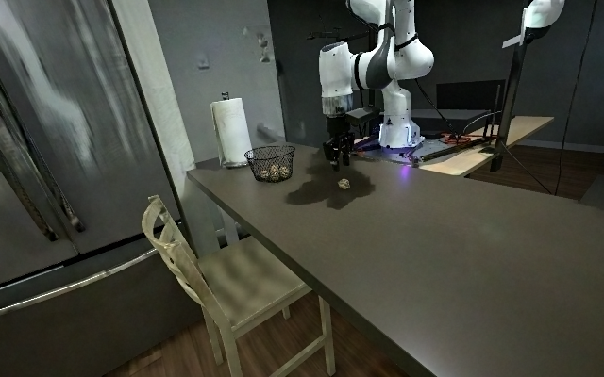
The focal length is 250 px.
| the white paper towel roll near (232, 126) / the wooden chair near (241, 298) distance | 71.9 cm |
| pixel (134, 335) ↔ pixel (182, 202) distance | 70.7 cm |
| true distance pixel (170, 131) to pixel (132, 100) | 19.2 cm |
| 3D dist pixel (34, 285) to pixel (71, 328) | 26.0 cm |
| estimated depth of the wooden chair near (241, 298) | 83.9 cm |
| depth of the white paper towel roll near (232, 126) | 112.5 cm |
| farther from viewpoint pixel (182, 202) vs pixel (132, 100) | Pixel (182, 202) |
